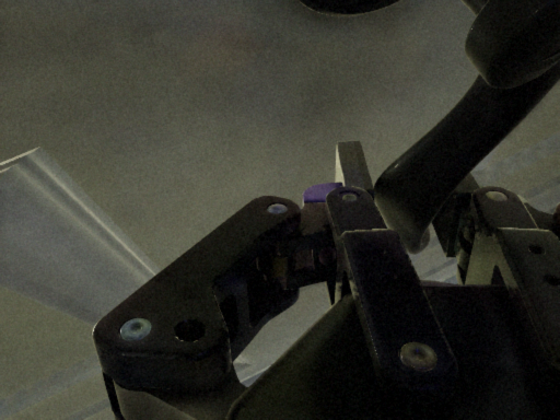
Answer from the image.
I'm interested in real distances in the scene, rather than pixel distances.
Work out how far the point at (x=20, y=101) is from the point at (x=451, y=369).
about 10.7 cm
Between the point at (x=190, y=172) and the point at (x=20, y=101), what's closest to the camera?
the point at (x=20, y=101)
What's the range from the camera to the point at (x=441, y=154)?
about 12.4 cm
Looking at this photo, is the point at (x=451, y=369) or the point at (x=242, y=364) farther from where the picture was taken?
the point at (x=242, y=364)
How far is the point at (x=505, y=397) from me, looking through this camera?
about 7.5 cm
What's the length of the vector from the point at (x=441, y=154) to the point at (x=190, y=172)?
about 8.9 cm
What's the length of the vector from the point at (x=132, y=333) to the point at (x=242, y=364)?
about 62.2 cm
